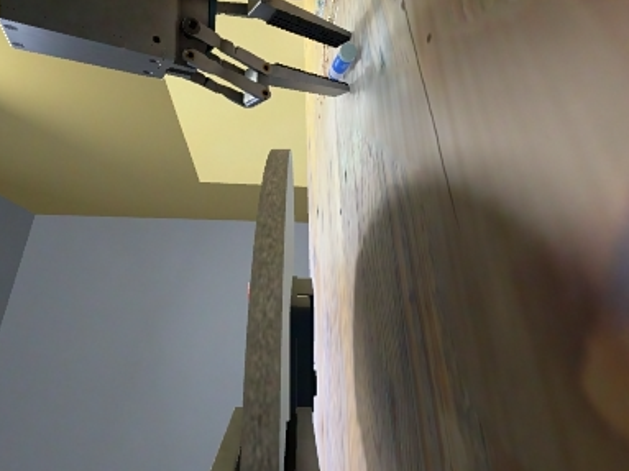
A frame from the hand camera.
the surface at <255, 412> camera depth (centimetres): 8.4
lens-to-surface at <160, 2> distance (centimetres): 17.4
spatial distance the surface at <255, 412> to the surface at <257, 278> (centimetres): 3.1
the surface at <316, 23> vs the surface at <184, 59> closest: surface at <184, 59>
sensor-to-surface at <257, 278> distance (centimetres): 9.3
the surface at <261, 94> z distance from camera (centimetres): 22.3
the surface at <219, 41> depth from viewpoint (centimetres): 20.2
